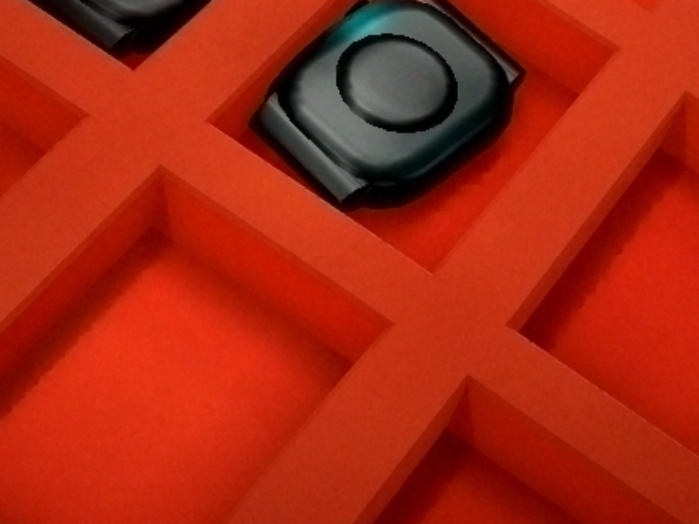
Give me the range from the camera to point (315, 353). [cm] Just the number.
33
Which object, point (561, 15) or point (64, 441), has more distance to the camera?
point (561, 15)
Find the depth of the black watch at (337, 102). [cm] Just the number.
35
